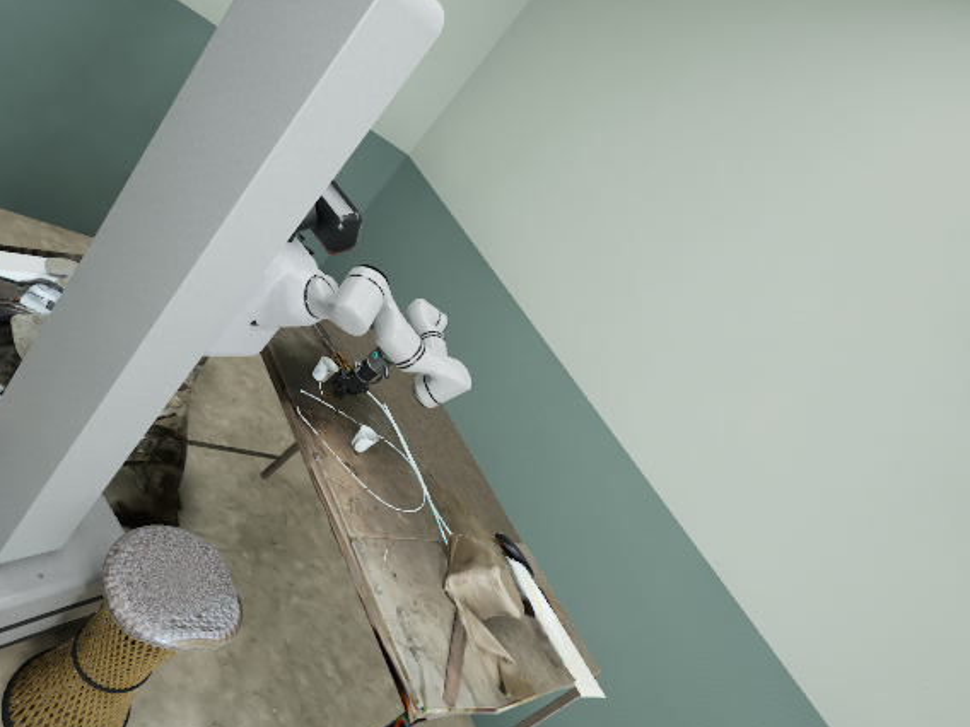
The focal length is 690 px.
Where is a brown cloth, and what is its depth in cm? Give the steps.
Pixel: (473, 596)
Edges: (463, 622), (518, 592)
Span in pixels = √((518 - 463)² + (622 - 592)²) = 63 px
Physical span ≈ 13.4 cm
Depth = focal length × physical span / span in pixels = 690 × 13.4 / 63 = 146.8 cm
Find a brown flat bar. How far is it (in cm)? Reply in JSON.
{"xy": [455, 645], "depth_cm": 137.8}
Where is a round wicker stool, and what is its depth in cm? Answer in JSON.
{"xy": [152, 615], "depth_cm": 134.2}
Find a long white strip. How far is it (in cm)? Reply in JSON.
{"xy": [569, 657], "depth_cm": 162.6}
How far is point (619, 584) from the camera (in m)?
2.22
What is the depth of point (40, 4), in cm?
226.0
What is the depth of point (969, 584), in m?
1.65
